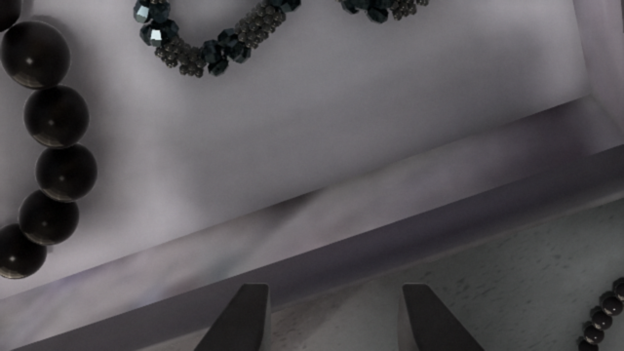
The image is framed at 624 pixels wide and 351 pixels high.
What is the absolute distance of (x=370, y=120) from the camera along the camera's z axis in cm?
18.3

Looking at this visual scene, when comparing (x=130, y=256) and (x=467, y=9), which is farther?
(x=130, y=256)

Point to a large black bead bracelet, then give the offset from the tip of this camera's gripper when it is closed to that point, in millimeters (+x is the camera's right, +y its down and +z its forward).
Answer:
(51, 110), offset (-64, -36, 50)

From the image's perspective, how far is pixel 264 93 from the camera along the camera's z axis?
17.8 cm

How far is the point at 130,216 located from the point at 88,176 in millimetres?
24

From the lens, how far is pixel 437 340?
96mm

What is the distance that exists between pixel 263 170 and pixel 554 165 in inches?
2.89

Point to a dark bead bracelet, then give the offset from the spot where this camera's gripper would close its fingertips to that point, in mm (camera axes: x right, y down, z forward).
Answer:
(215,58), offset (-26, -48, 49)

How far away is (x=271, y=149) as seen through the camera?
0.187 meters

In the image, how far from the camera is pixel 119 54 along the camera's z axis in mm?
171

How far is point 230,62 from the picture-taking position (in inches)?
6.80

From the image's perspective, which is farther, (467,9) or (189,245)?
(189,245)

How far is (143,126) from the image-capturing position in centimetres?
18.2

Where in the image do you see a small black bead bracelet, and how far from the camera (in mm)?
[599,316], 222 mm

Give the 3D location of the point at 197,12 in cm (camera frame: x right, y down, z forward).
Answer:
(-2.7, -3.8, 16.5)

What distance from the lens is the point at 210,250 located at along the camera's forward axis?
0.193m

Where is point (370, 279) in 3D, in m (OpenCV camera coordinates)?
(0.014, 0.024, 0.164)

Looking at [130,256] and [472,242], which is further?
[130,256]

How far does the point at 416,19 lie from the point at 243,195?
6.6 centimetres

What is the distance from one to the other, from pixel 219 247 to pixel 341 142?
0.142 ft
